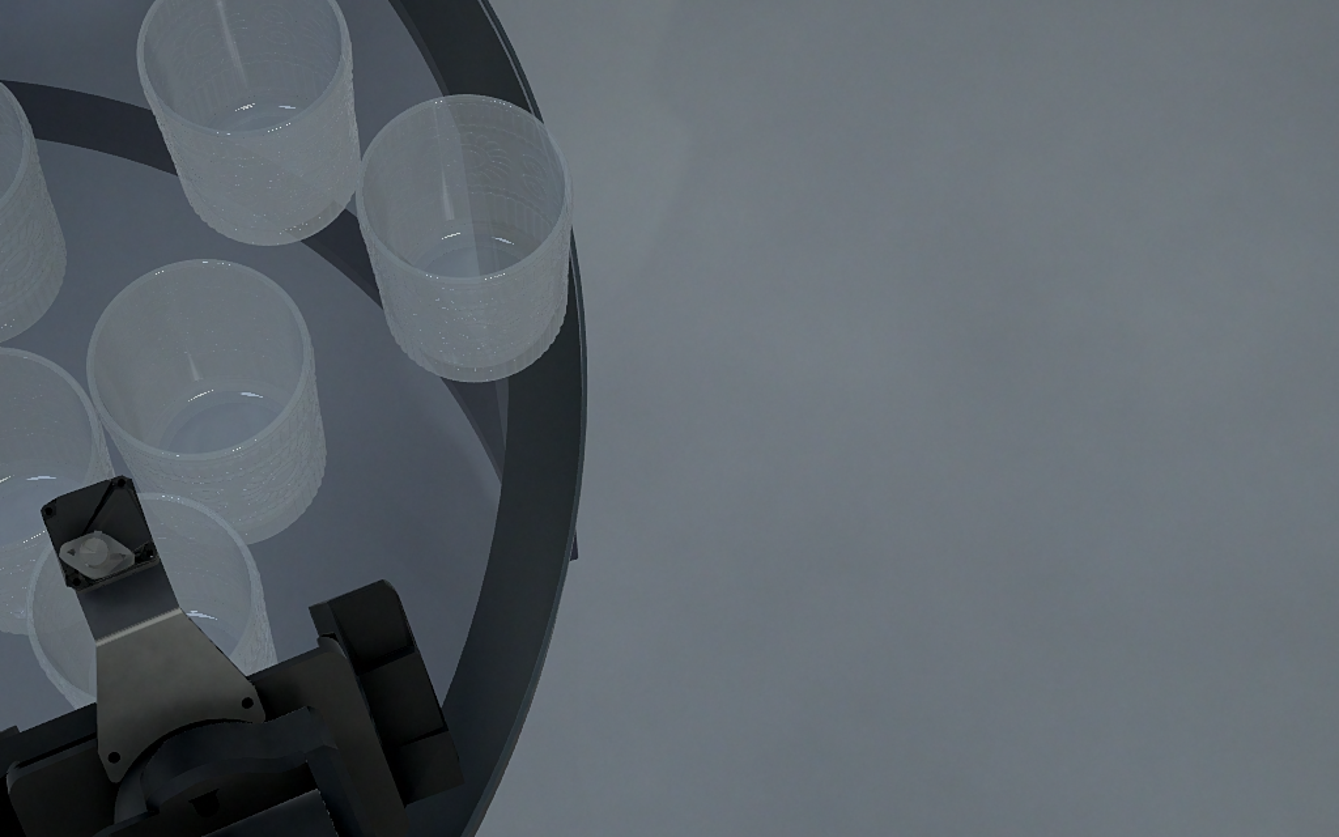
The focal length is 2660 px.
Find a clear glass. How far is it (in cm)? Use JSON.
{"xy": [466, 194], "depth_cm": 103.4}
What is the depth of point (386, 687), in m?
0.798
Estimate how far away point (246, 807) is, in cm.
71.7
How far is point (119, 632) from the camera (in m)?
0.742
